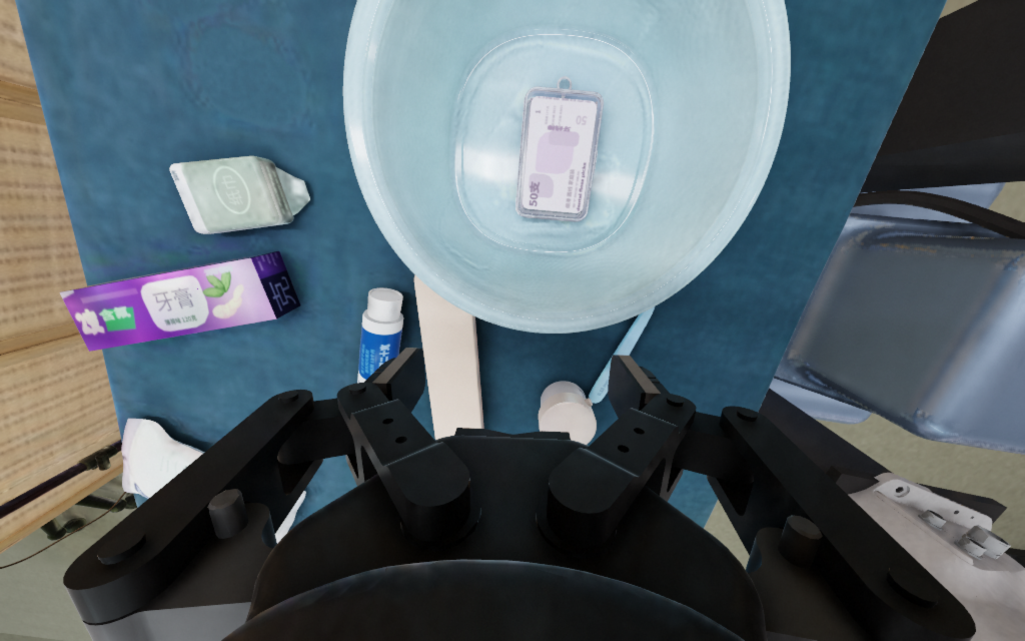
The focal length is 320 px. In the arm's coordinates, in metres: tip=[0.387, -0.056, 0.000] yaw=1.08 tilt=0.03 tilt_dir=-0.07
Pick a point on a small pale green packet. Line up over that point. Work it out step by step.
Small pale green packet: pixel (235, 203)
Spot straight below the gripper: (517, 316)
Gap right in the image ≈ -0.239 m
Gap up in the image ≈ 0.072 m
Image right, in the arm's axes = (cos(yaw), sin(yaw)) = (cos(1.08), sin(1.08)) = (0.471, 0.882)
Image up, in the arm's axes = (-sin(yaw), cos(yaw)) = (-0.882, 0.471)
Move = gap right · image right + gap up · image up = -0.239 · (0.471, 0.882) + 0.072 · (-0.882, 0.471) = (-0.176, -0.177) m
Goal = tip + move = (0.387, -0.056) + (-0.176, -0.177) = (0.211, -0.233) m
Length of the move = √((-0.176)² + (-0.177)²) = 0.250 m
Lined up already (within 0.02 m)? 0.250 ≥ 0.02, so no
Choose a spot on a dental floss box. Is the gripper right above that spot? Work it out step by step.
Dental floss box: pixel (570, 134)
Spot straight below the gripper: (517, 316)
Gap right in the image ≈ 0.036 m
Gap up in the image ≈ 0.128 m
Image right, in the arm's axes = (cos(yaw), sin(yaw)) = (cos(1.08), sin(1.08)) = (0.471, 0.882)
Image up, in the arm's axes = (-sin(yaw), cos(yaw)) = (-0.882, 0.471)
Move = gap right · image right + gap up · image up = 0.036 · (0.471, 0.882) + 0.128 · (-0.882, 0.471) = (-0.096, 0.092) m
Goal = tip + move = (0.387, -0.056) + (-0.096, 0.092) = (0.291, 0.036) m
Length of the move = √((-0.096)² + 0.092²) = 0.133 m
Lined up (within 0.02 m)? 0.133 ≥ 0.02, so no
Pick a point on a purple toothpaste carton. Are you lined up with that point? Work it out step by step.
Purple toothpaste carton: pixel (97, 307)
Spot straight below the gripper: (517, 316)
Gap right in the image ≈ -0.373 m
Gap up in the image ≈ -0.019 m (measured parallel to the ground, though from here the point appears above the landing spot)
Image right, in the arm's axes = (cos(yaw), sin(yaw)) = (cos(1.08), sin(1.08)) = (0.471, 0.882)
Image up, in the arm's axes = (-sin(yaw), cos(yaw)) = (-0.882, 0.471)
Move = gap right · image right + gap up · image up = -0.373 · (0.471, 0.882) + (-0.019) · (-0.882, 0.471) = (-0.159, -0.338) m
Goal = tip + move = (0.387, -0.056) + (-0.159, -0.338) = (0.228, -0.394) m
Length of the move = √((-0.159)² + (-0.338)²) = 0.374 m
Lined up (within 0.02 m)? 0.374 ≥ 0.02, so no
